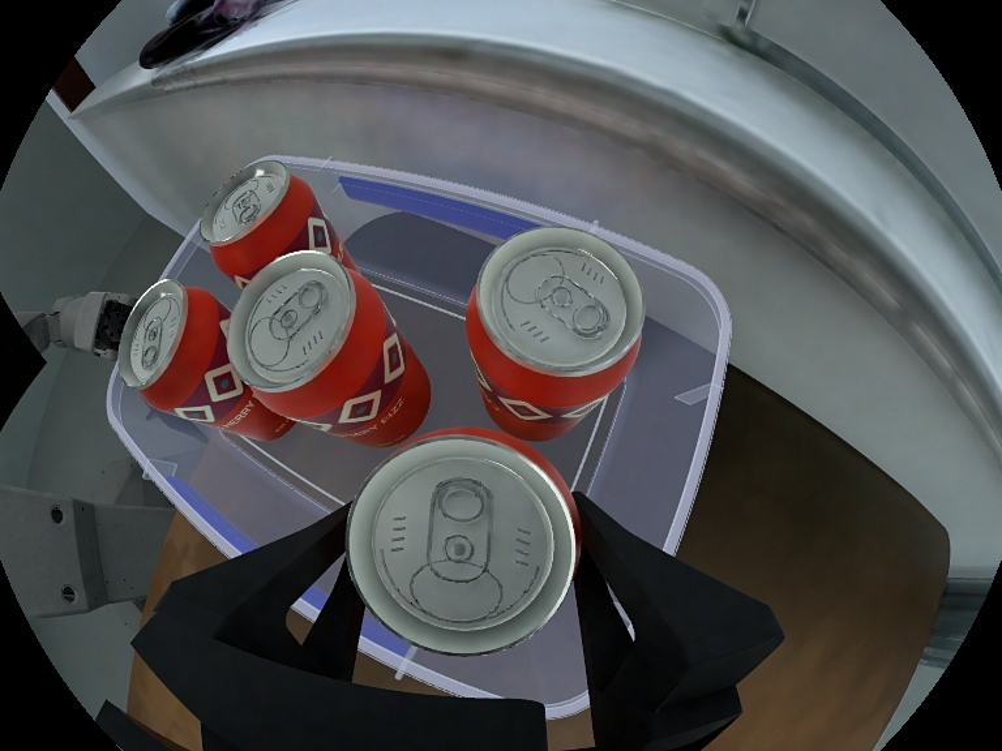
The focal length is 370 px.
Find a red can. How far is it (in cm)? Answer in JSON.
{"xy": [535, 313], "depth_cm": 11.4}
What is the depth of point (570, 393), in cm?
11.5
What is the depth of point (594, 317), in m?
0.114
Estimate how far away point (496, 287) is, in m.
0.119
